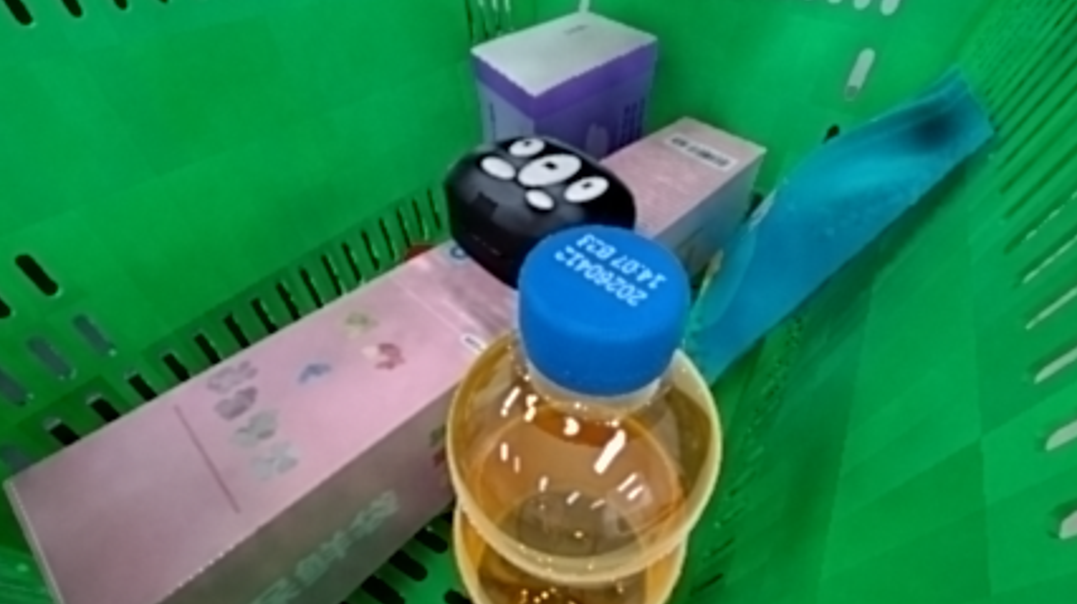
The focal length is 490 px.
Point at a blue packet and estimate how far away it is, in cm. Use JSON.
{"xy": [908, 150], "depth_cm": 15.7}
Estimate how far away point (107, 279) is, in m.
0.162
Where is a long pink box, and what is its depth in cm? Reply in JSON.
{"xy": [127, 531], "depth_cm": 10.0}
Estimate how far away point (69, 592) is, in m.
0.092
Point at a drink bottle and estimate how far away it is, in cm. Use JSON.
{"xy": [542, 569], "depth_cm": 9.1}
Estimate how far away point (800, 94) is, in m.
0.268
